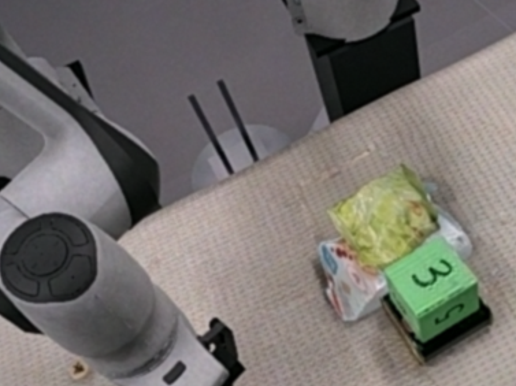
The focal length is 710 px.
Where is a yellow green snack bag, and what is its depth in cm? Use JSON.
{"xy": [386, 229], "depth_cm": 81.0}
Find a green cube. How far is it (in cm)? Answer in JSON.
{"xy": [427, 290], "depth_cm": 70.9}
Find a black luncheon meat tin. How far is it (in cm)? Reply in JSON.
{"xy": [392, 311], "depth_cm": 78.1}
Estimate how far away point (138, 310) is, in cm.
54.4
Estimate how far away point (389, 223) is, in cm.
81.0
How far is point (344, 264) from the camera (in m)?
0.83
